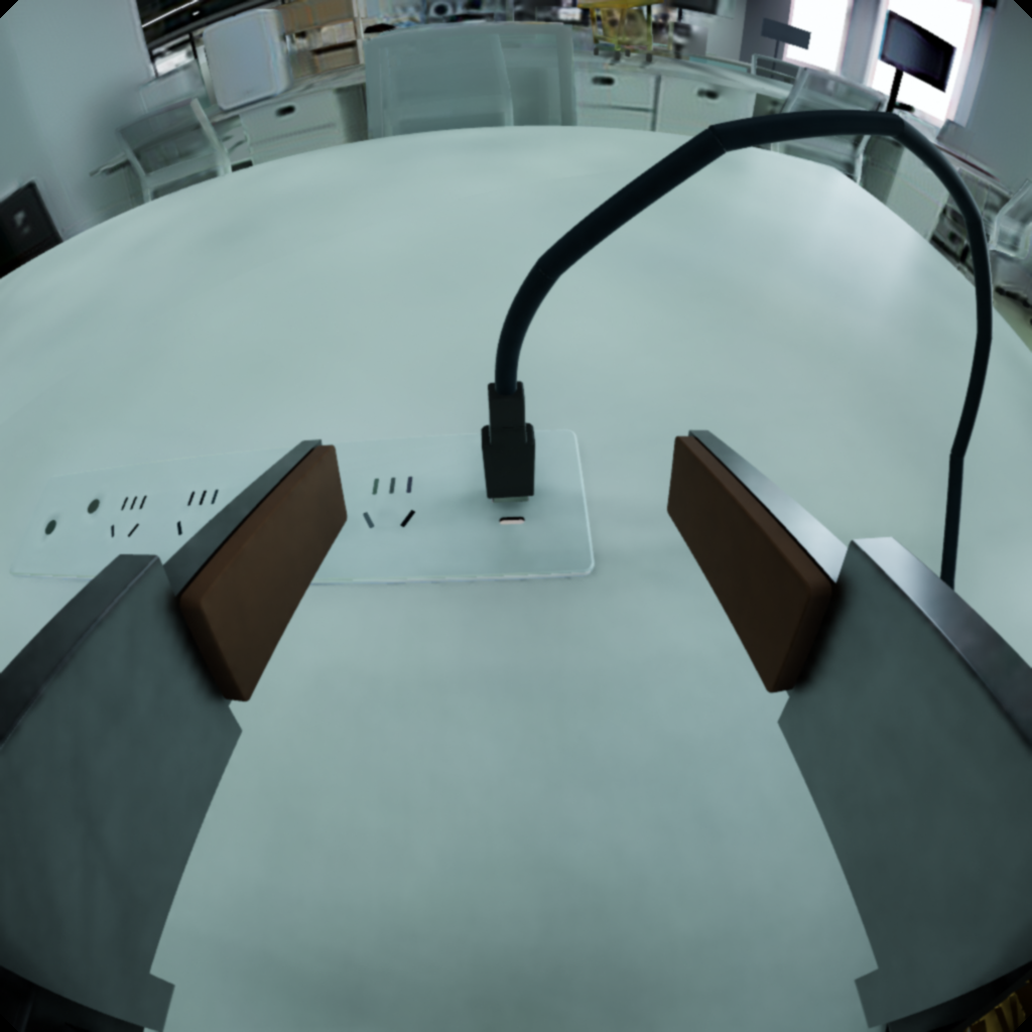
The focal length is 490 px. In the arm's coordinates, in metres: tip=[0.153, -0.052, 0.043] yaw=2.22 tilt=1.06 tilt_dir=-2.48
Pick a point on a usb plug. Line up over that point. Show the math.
Usb plug: pixel (507, 429)
Spot straight below the gripper: (515, 624)
Gap right in the image ≈ -0.001 m
Gap up in the image ≈ 0.041 m
Image right, in the arm's axes = (cos(yaw), sin(yaw)) = (cos(2.22), sin(2.22)) = (-0.605, 0.797)
Image up, in the arm's axes = (-sin(yaw), cos(yaw)) = (-0.797, -0.605)
Move = gap right × image right + gap up × image up = -0.001 × (-0.605, 0.797) + 0.041 × (-0.797, -0.605) = (-0.032, -0.026) m
New position = tip + move = (0.153, -0.052) + (-0.032, -0.026) = (0.121, -0.078) m
Distance to move = √((-0.032)² + (-0.026)²) = 0.041 m
Lined up already (within 0.02 m)? 0.041 ≥ 0.02, so no
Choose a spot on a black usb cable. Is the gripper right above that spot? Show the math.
Black usb cable: pixel (640, 188)
Spot straight below the gripper: (515, 624)
Gap right in the image ≈ 0.025 m
Gap up in the image ≈ 0.034 m
Image right, in the arm's axes = (cos(yaw), sin(yaw)) = (cos(2.22), sin(2.22)) = (-0.605, 0.797)
Image up, in the arm's axes = (-sin(yaw), cos(yaw)) = (-0.797, -0.605)
Move = gap right × image right + gap up × image up = 0.025 × (-0.605, 0.797) + 0.034 × (-0.797, -0.605) = (-0.042, -0.001) m
New position = tip + move = (0.153, -0.052) + (-0.042, -0.001) = (0.111, -0.053) m
Distance to move = √((-0.042)² + (-0.001)²) = 0.042 m
Lined up (within 0.02 m)? 0.042 ≥ 0.02, so no
